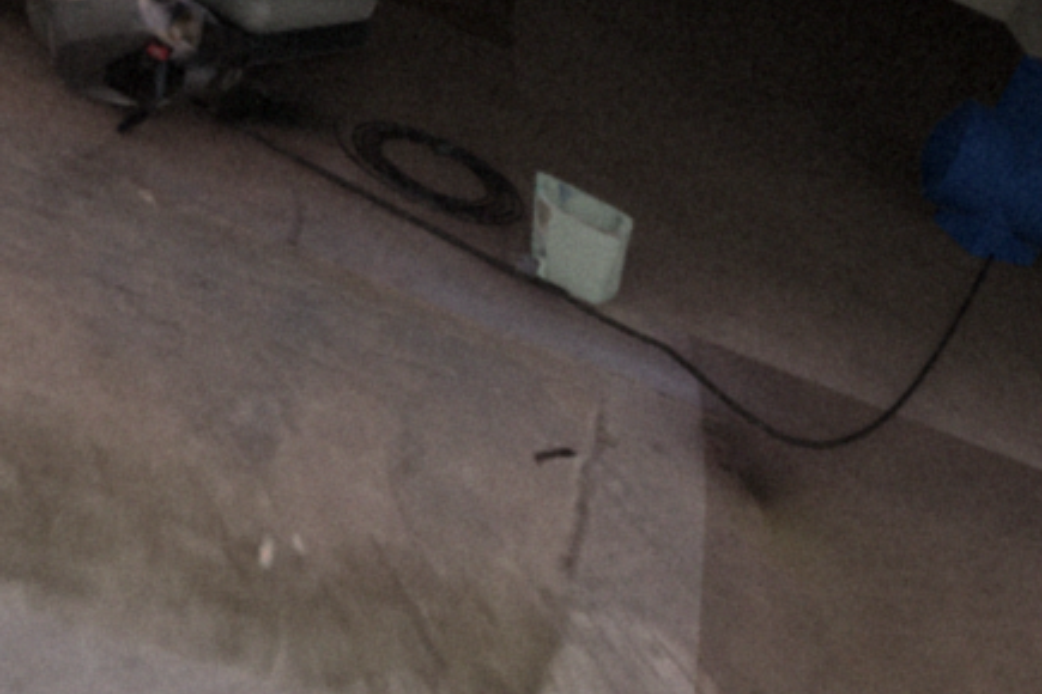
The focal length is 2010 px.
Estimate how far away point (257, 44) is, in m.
4.23
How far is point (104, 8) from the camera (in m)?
3.63
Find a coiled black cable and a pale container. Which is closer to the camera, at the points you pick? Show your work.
Coiled black cable: at (487, 171), depth ≈ 443.3 cm
Pale container: at (585, 228), depth ≈ 397.0 cm
Depths: 397.0 < 443.3
Closer to the camera: pale container
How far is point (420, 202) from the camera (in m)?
4.12
